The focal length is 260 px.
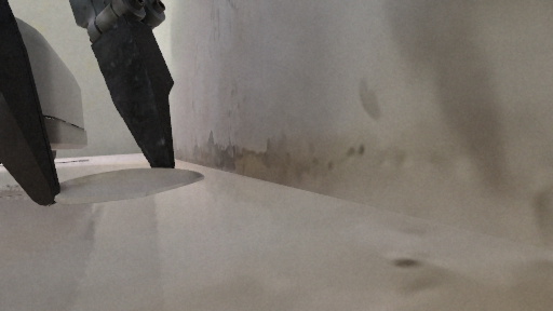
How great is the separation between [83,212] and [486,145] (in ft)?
0.812

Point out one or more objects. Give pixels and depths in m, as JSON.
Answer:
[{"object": "pale flat fragment", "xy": [96, 193], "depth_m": 0.058}]

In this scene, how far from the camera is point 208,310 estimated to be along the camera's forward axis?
2.73 inches

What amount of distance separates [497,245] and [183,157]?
734mm

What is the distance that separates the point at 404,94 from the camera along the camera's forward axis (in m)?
0.139

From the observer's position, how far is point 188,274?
89 mm

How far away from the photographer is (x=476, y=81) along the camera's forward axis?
0.110 meters

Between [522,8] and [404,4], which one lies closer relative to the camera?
[522,8]

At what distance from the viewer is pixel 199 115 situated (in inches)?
21.39

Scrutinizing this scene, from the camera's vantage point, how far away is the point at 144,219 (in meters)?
0.160

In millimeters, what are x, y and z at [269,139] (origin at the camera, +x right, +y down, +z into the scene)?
(-8, -17, 277)

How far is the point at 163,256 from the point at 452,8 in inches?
6.57

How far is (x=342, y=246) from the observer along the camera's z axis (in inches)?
4.14

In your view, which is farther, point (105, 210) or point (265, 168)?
point (265, 168)

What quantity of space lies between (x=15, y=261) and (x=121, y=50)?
9.9 cm

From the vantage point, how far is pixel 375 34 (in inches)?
6.04

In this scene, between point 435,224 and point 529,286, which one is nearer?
point 529,286

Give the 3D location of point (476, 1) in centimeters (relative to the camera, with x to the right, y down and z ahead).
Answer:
(8.5, -6.5, 10.8)
